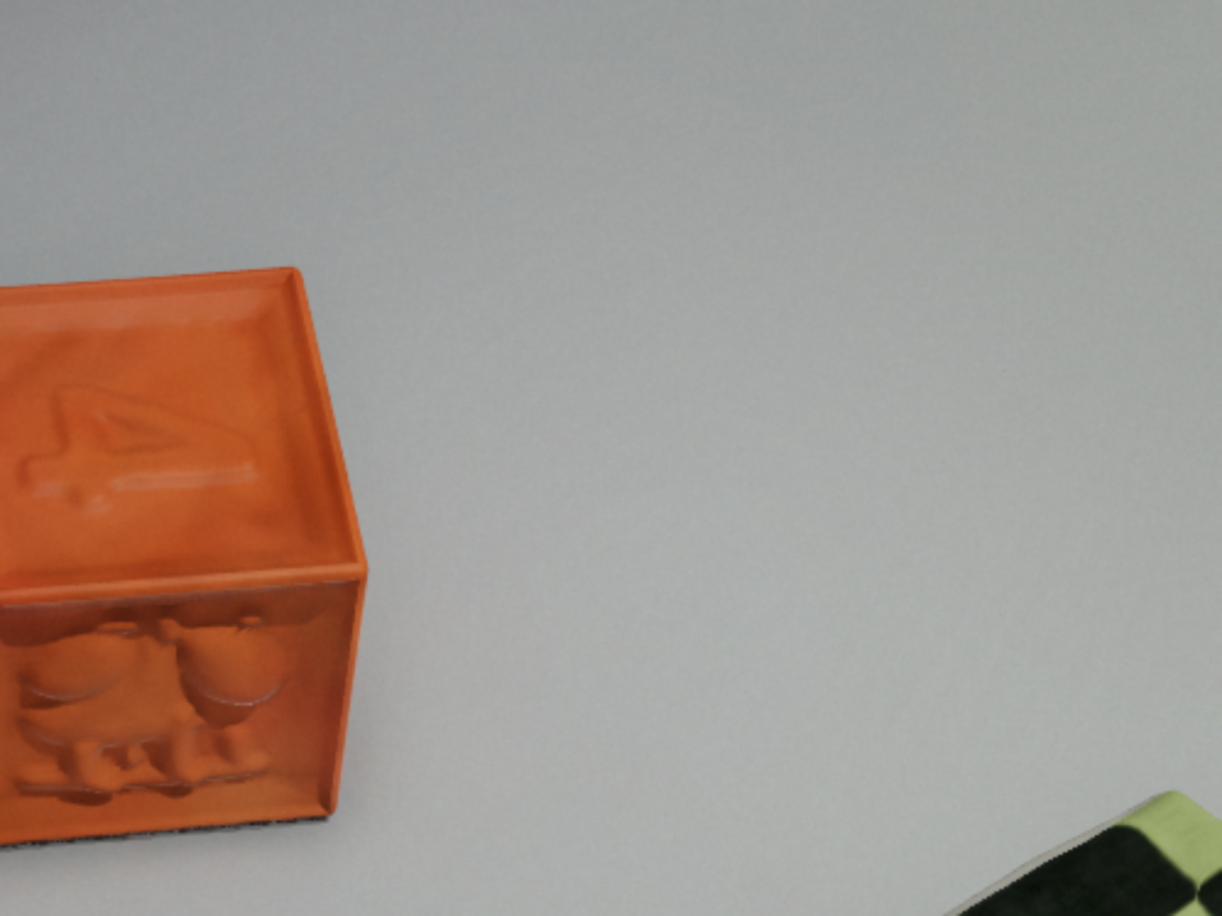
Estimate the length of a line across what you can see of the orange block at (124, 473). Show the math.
Real span ≈ 7.4 cm
Endpoints: (107, 279), (156, 830)
Span in pixels = √((156 - 107)² + (830 - 279)²) = 553 px
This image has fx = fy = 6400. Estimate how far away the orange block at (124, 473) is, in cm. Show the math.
Distance = focal length × real span / span in pixels = 6400 × 7.4 / 553 = 85.6 cm
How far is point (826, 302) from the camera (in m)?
0.934
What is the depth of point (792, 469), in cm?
91.4
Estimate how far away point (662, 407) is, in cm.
91.9
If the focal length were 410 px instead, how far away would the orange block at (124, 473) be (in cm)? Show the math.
Distance = focal length × real span / span in pixels = 410 × 7.4 / 553 = 5.5 cm
